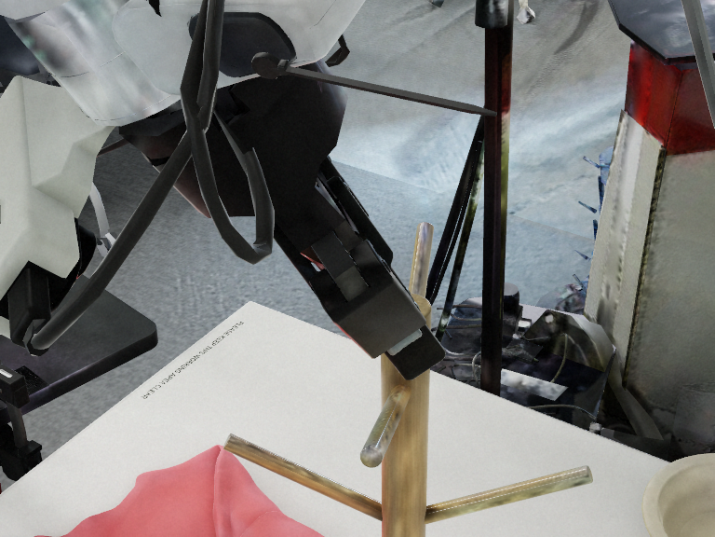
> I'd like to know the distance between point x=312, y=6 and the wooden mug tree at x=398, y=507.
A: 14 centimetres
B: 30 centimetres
B
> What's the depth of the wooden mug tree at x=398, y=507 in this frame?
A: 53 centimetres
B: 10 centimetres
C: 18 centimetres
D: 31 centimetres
A
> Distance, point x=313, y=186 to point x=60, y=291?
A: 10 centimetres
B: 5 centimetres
A
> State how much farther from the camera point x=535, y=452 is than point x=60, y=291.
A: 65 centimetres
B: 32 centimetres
A
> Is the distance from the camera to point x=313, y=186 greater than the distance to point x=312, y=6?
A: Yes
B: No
A
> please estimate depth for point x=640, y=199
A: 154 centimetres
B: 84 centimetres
A
